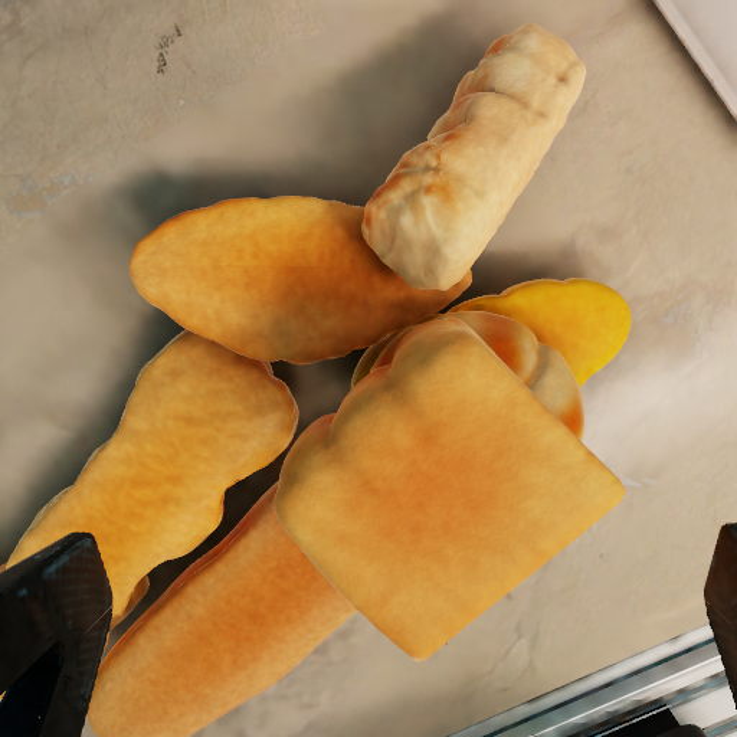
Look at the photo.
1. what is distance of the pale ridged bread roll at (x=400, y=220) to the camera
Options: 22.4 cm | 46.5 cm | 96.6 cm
22.4 cm
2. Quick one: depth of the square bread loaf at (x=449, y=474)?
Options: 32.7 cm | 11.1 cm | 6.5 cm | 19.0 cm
19.0 cm
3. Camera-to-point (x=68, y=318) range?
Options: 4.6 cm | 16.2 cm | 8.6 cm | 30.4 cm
30.4 cm
